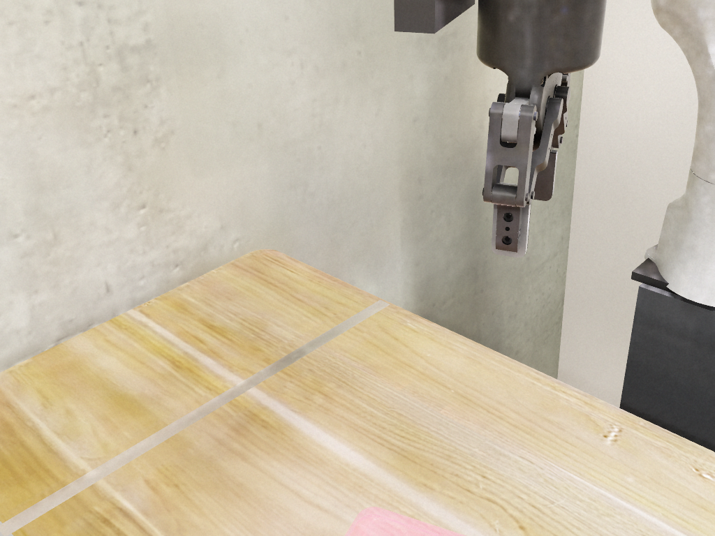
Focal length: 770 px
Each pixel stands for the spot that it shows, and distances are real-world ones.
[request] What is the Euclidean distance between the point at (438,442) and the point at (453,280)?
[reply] My estimate is 770 mm.
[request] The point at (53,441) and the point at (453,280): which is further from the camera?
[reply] the point at (453,280)
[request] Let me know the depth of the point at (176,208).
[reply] I'd say 952 mm.
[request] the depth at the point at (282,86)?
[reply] 1017 mm.
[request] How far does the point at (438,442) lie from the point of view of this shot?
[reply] 718 mm from the camera.
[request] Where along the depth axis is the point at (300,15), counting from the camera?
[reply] I'd say 1003 mm.
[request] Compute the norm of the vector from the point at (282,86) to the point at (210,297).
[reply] 293 mm or so.
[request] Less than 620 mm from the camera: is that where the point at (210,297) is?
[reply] No.
